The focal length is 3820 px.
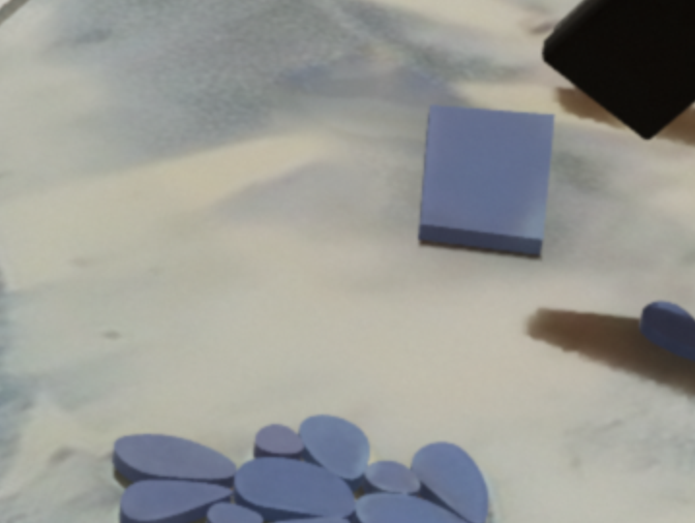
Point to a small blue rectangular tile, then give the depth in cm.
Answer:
[490, 177], 60.8 cm

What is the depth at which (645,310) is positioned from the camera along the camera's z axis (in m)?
0.58

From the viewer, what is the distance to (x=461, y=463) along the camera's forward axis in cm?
54.9

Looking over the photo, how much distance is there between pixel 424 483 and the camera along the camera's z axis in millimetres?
544

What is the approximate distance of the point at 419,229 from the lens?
0.60 meters

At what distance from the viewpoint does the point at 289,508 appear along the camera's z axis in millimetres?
536

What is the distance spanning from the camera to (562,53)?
1.837 ft

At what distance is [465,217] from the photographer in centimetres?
59.8

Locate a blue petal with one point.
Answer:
(463, 477)

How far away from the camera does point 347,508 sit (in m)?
0.54
